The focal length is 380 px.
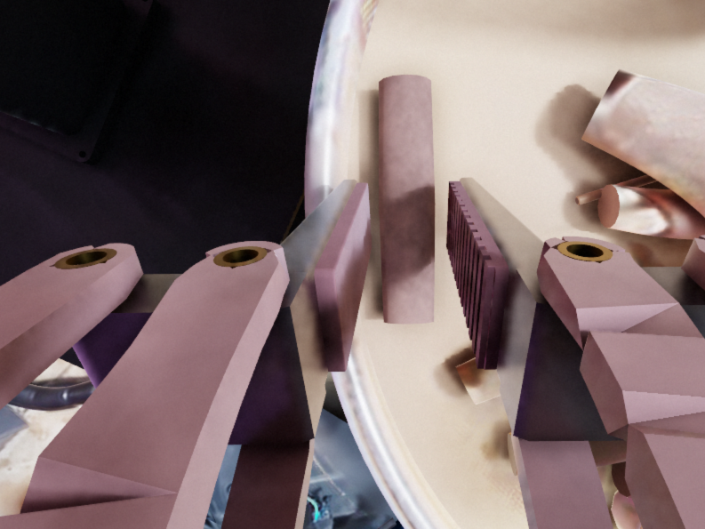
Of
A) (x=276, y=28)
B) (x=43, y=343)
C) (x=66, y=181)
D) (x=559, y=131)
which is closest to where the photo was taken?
(x=43, y=343)

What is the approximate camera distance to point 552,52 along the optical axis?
117mm

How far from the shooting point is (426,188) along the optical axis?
11.3cm

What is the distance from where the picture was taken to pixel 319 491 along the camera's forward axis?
19.70 inches

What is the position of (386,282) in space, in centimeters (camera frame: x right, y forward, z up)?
(1.2, 11.6, -0.6)

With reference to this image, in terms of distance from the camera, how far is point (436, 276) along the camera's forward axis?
0.123m

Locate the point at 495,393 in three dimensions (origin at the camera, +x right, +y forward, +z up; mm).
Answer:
(46, 110, -40)

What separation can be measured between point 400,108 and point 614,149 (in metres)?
0.063

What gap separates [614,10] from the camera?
0.374 ft

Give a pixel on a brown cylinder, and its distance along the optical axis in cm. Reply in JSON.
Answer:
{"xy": [396, 163], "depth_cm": 11.3}

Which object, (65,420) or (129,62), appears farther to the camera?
(65,420)

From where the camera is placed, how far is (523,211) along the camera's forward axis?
0.388ft

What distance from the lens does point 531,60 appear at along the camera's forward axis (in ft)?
0.387

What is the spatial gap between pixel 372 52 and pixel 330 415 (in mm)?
490

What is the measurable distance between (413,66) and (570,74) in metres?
0.051

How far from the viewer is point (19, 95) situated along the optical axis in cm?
35.2

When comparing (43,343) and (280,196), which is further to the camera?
(280,196)

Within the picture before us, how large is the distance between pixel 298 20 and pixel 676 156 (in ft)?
1.281
